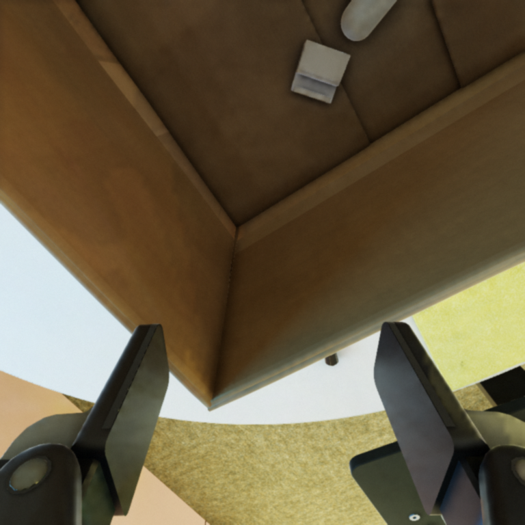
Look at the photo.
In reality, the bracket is 1.7 inches wide.
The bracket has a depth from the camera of 12.4 inches.
